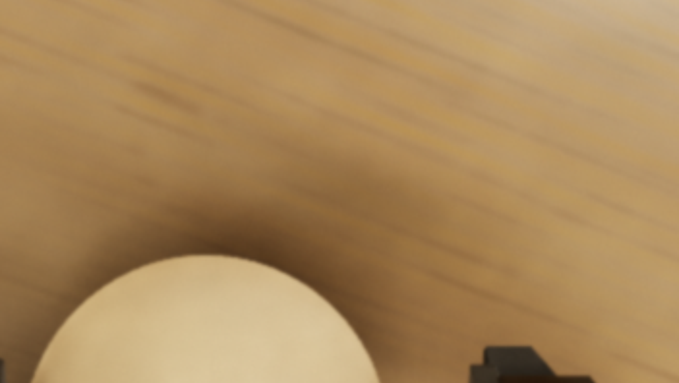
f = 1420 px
How far does pixel (x=93, y=29) lie from the point of view of this shot?
(A) 10.7 cm
(B) 15.9 cm
Answer: B
From the camera, how far is pixel (x=362, y=84)?
(A) 16.5 cm
(B) 31.6 cm
Answer: A
Is the camera more than 24 cm away from pixel (x=173, y=331)?
(A) Yes
(B) No
Answer: B
please estimate depth for pixel (x=662, y=236)
(A) 8.2 cm
(B) 17.7 cm
(C) 38.0 cm
(D) 81.5 cm
Answer: B
Length of the straight line joining pixel (x=556, y=0) and pixel (x=173, y=331)?
(A) 5.7 cm
(B) 3.9 cm
Answer: A
Guess how far pixel (x=556, y=0) is from the lens.
(A) 16.2 cm
(B) 25.6 cm
Answer: A
Could you estimate how far pixel (x=211, y=252) is from the camera?
(A) 17.3 cm
(B) 11.1 cm
Answer: A
So how far away from us is pixel (x=184, y=72) in this picture?
(A) 1.9 cm
(B) 3.9 cm
(C) 8.0 cm
(D) 16.2 cm
Answer: D
